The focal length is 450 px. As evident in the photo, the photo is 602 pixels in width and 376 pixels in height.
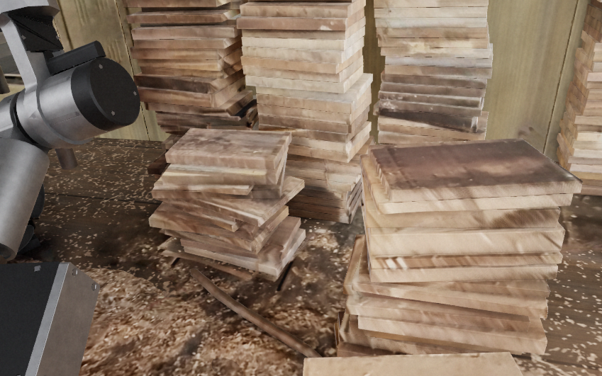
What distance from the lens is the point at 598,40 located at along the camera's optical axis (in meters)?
0.607

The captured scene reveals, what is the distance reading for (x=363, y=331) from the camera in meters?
0.418

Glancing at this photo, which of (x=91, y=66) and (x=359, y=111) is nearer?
(x=91, y=66)

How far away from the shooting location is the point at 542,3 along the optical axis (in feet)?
2.230

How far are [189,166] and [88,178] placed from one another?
38.8 cm

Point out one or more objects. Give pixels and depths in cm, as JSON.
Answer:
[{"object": "dark shingle", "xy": [435, 166], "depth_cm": 36.8}, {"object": "wooden shingle", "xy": [437, 275], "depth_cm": 36.4}]

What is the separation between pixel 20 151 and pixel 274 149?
300mm

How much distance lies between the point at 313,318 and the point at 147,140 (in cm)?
66.4

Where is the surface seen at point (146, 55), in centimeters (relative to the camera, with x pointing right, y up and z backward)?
(-22.6, 19.5, -66.2)

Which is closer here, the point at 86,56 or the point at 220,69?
the point at 86,56

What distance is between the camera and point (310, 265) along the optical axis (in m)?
0.606

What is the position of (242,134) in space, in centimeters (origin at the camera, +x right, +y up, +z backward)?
(-8.1, 7.5, -62.7)

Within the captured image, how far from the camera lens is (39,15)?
350 millimetres

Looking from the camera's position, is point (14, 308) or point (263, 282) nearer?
point (14, 308)

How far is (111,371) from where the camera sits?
0.477m

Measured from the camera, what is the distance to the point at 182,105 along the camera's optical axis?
2.233ft

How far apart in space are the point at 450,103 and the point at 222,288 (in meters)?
0.404

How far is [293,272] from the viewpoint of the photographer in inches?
23.47
